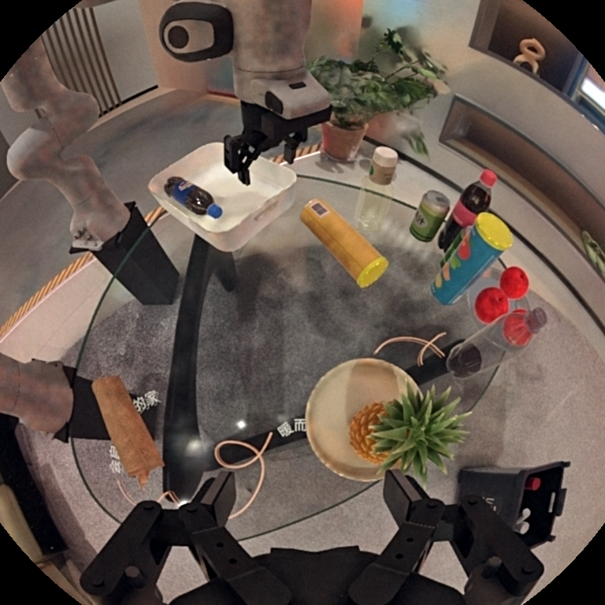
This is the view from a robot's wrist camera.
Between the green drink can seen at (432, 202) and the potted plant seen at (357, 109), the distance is 0.735 meters.
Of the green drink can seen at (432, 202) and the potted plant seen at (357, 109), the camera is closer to the green drink can.
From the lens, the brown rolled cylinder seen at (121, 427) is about 0.306 meters away.
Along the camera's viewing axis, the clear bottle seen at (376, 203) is 0.473 meters out.
